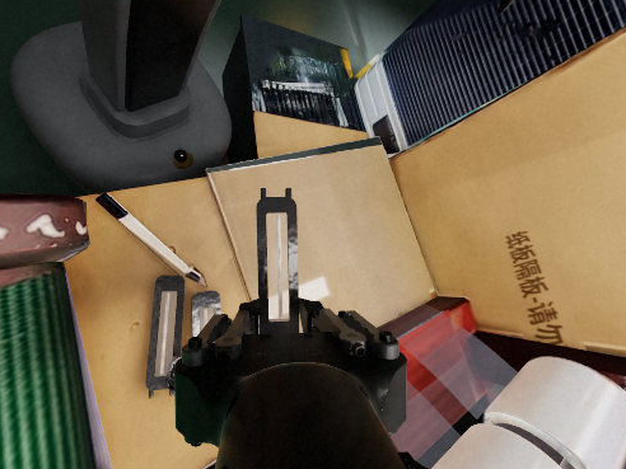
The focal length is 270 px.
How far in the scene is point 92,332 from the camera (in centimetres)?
25.5

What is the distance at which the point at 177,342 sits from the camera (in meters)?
0.280

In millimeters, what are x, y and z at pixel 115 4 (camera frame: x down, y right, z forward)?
(-340, -293, 356)

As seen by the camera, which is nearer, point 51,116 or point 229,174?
point 229,174

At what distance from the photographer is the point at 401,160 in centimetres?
53.9

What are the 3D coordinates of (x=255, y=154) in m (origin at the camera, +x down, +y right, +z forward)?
(-0.271, -0.203, 0.894)

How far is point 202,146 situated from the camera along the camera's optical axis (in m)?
0.829

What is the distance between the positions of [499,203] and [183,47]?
25.78 inches

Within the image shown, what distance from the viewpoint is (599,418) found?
0.306m

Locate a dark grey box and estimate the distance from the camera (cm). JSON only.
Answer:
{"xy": [306, 65], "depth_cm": 104.6}

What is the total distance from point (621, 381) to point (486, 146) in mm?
314

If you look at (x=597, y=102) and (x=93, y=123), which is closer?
(x=597, y=102)

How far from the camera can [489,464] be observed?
250 mm

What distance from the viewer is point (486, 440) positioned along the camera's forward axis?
273 mm

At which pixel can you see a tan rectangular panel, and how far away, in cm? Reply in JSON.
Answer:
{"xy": [342, 200], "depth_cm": 46.6}

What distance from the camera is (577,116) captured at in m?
0.341

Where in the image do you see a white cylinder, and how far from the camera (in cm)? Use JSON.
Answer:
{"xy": [583, 406], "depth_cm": 31.3}

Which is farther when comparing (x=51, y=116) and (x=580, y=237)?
(x=51, y=116)

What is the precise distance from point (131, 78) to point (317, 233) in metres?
0.526

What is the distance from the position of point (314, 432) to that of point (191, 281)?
0.983ft
